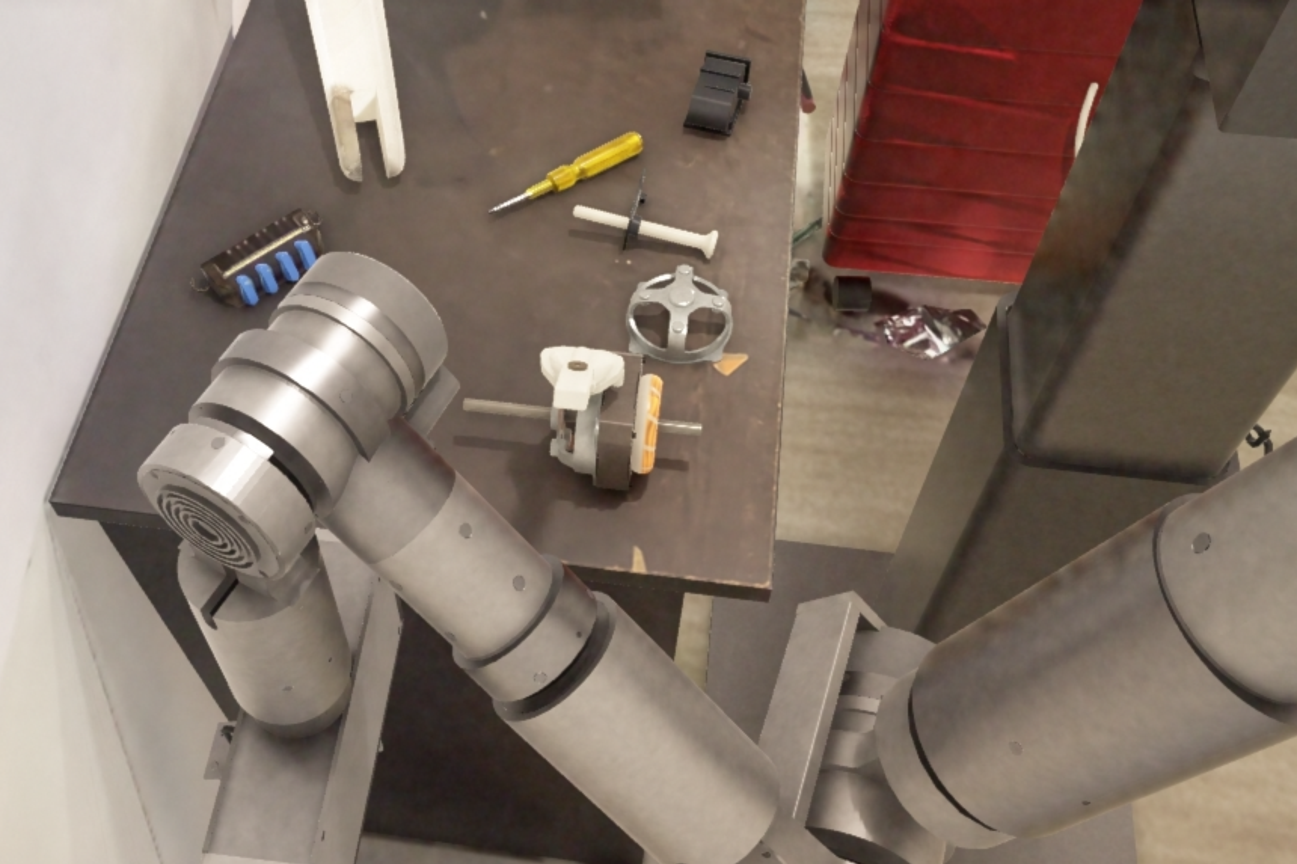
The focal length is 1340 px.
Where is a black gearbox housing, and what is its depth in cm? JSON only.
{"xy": [703, 113], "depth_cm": 101.7}
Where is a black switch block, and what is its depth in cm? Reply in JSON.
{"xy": [236, 285], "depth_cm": 94.2}
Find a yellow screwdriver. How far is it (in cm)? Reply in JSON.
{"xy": [613, 148], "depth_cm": 101.0}
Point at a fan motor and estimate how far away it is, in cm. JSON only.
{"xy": [608, 418], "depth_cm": 80.8}
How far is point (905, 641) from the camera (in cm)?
61.2
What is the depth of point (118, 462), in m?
0.884
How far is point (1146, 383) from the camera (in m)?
0.859
